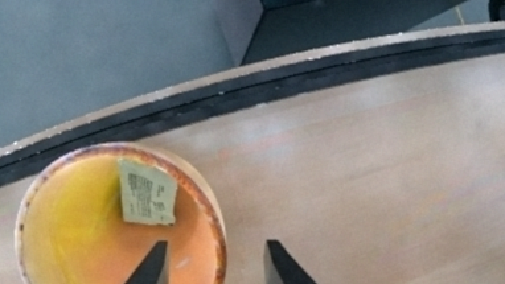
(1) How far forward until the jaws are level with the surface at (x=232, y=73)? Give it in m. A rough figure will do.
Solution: 0.12
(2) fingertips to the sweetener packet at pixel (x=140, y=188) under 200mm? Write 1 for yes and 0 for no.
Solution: 1
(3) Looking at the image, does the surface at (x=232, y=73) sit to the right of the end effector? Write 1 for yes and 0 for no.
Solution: 1
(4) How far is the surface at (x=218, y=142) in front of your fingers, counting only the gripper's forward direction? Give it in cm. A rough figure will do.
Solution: 10
